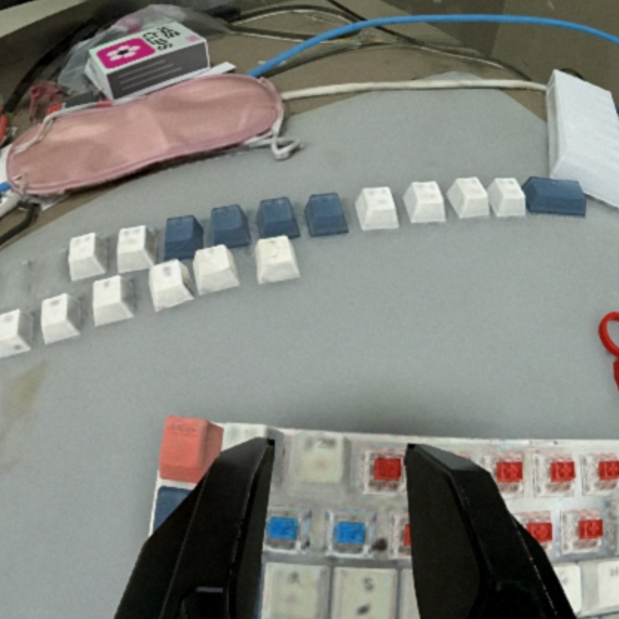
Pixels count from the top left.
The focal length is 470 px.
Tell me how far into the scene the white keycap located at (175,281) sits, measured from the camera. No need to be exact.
About 0.19 m
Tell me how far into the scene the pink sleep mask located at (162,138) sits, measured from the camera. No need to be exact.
About 0.24 m
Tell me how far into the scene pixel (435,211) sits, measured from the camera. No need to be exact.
About 0.22 m
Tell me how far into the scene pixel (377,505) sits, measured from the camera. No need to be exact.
About 0.13 m
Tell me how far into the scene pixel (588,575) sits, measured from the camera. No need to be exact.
About 0.11 m
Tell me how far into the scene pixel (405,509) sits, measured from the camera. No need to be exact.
About 0.13 m
